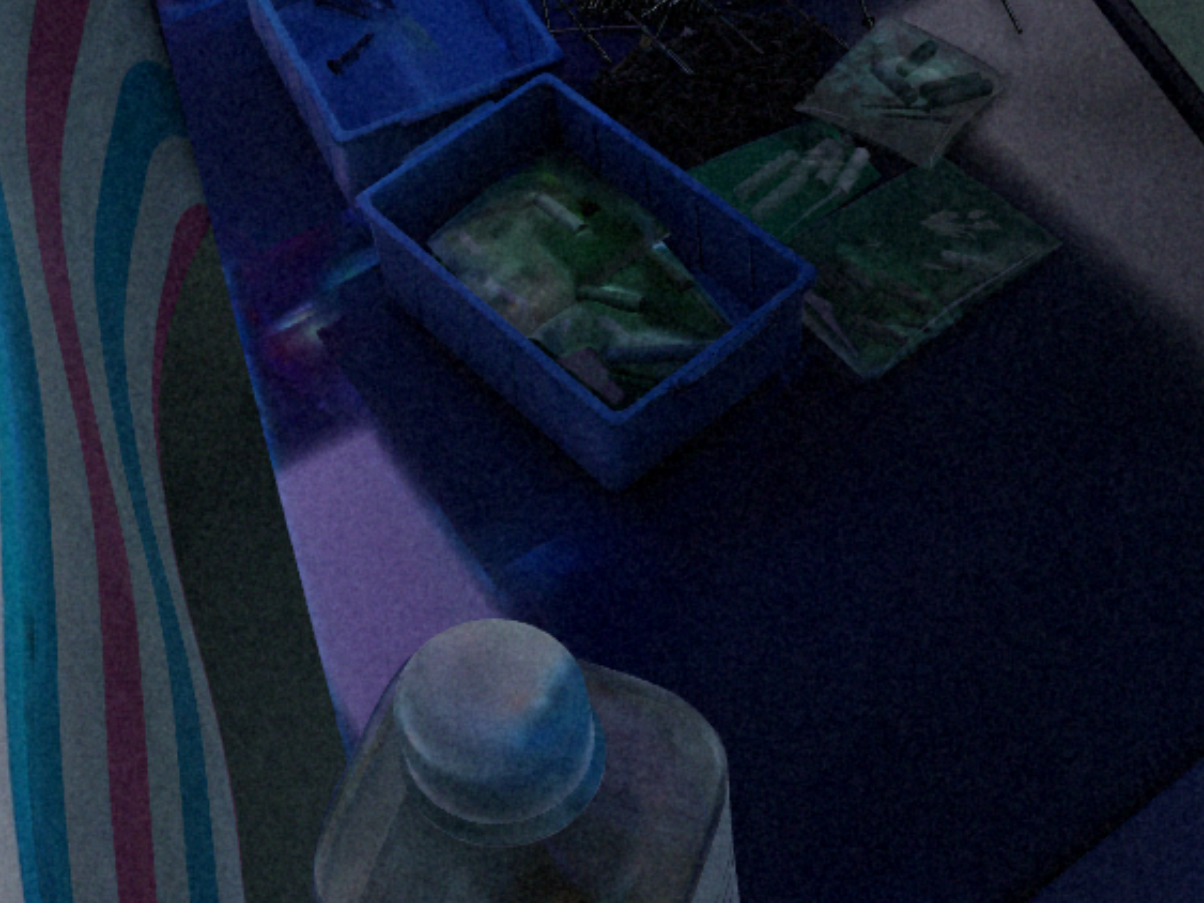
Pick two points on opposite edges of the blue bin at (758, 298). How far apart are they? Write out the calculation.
Physical size ≈ 14.7 cm
Edges: (436, 134), (737, 401)
Size in the image = √((737 − 436)² + (401 − 134)²) = 402 px
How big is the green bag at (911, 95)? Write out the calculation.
Physical size ≈ 5.8 cm
Edges: (839, 59), (970, 125)
Size in the image = √((970 − 839)² + (125 − 59)²) = 147 px
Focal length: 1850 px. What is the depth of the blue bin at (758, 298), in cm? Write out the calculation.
Distance from the camera = focal length × physical size ÷ size in the image = 1850 × 14.7 ÷ 402 = 67.6 cm
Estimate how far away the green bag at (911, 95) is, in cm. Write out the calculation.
Distance from the camera = focal length × physical size ÷ size in the image = 1850 × 5.8 ÷ 147 = 73.0 cm
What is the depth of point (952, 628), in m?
0.58
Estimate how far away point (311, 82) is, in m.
0.70
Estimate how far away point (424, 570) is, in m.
0.62
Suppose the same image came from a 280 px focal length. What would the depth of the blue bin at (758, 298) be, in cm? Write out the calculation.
Distance from the camera = focal length × physical size ÷ size in the image = 280 × 14.7 ÷ 402 = 10.2 cm
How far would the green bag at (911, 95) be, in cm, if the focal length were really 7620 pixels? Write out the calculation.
Distance from the camera = focal length × physical size ÷ size in the image = 7620 × 5.8 ÷ 147 = 300.7 cm
